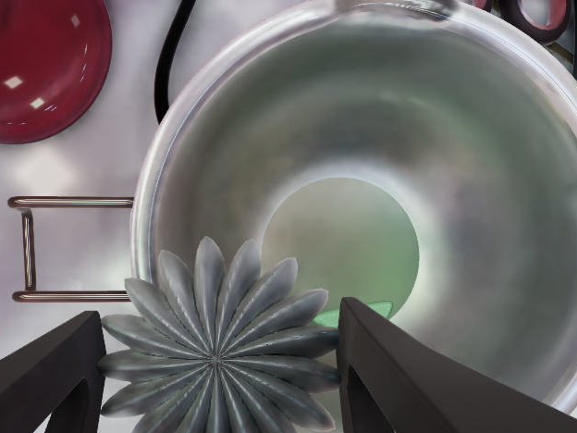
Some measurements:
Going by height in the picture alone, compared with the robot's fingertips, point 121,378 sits lower.
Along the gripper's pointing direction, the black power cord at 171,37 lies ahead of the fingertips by 195 mm.
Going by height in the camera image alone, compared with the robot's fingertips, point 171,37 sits higher.
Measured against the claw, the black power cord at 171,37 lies left.
